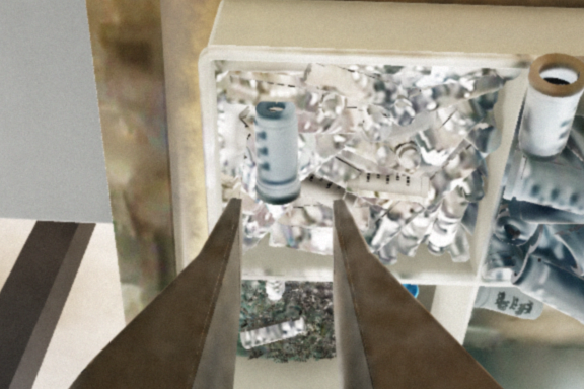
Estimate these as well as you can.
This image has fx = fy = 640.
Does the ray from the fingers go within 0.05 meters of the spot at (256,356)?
No
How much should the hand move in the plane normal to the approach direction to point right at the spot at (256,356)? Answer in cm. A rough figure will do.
2 left, 11 down
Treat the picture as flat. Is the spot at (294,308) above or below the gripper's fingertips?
Below
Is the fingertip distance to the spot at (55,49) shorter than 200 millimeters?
No
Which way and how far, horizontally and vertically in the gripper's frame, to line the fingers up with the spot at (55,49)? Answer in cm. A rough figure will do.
20 left, 4 down
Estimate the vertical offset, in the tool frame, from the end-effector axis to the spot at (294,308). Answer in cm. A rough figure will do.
8 down
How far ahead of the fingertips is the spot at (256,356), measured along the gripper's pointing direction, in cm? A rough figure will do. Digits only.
8
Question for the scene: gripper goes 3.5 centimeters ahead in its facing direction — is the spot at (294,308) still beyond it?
Yes
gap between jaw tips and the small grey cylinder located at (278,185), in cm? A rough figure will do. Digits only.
3
